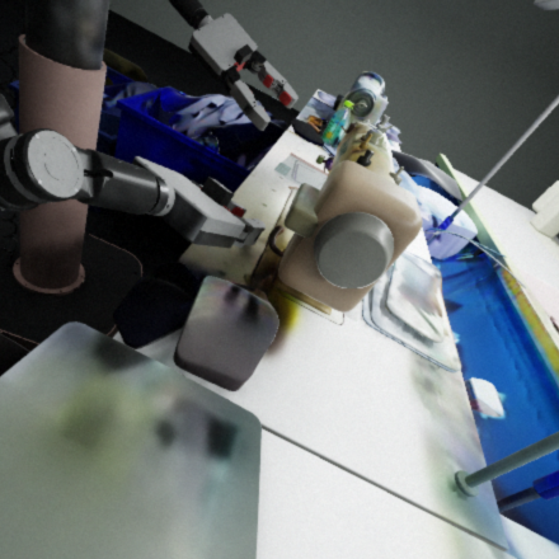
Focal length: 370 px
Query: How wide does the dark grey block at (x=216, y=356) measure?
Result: approx. 106 millimetres
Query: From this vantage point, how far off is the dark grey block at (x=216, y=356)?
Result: approx. 428 millimetres
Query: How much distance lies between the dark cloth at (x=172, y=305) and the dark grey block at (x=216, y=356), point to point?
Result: approx. 95 millimetres
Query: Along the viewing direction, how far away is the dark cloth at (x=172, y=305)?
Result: approx. 473 millimetres
